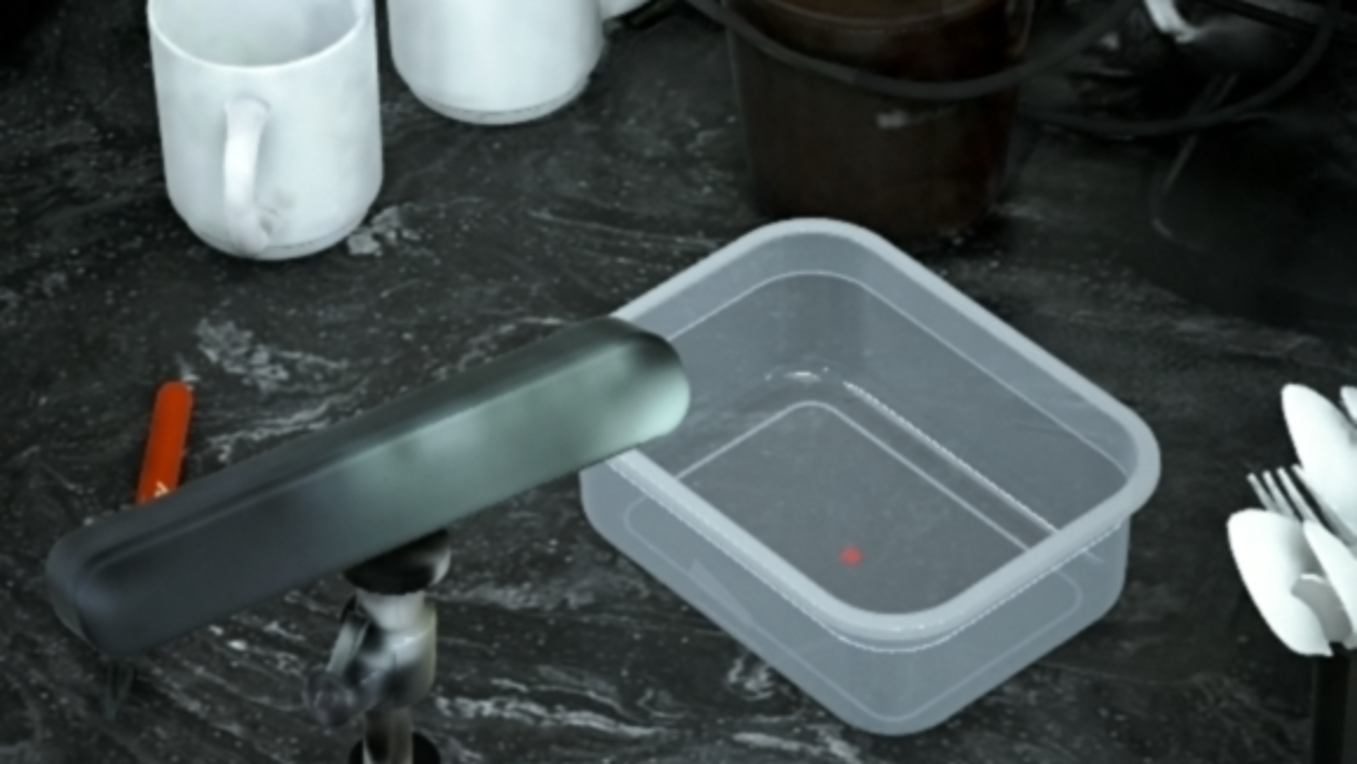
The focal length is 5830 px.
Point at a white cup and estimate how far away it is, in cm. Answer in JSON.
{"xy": [284, 38], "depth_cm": 206.9}
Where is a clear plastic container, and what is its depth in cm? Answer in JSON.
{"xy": [896, 516], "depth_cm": 194.0}
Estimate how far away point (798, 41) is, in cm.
197.3
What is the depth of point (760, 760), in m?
1.859
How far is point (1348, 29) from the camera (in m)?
2.132
